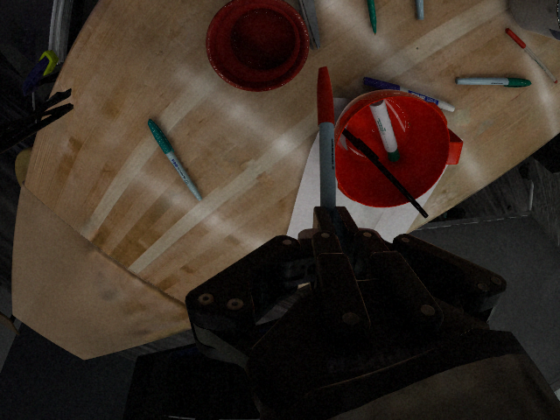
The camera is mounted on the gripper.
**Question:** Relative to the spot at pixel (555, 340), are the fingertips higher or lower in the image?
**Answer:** higher

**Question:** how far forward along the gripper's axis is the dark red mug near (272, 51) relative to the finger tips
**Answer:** 16.3 cm

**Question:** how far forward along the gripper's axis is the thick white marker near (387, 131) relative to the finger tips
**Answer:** 13.6 cm

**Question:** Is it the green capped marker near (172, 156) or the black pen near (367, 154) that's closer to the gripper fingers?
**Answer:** the black pen

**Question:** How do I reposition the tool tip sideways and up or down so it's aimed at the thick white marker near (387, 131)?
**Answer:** 9.2 cm to the right and 4.4 cm up

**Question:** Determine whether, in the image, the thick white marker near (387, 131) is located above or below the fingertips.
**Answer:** above

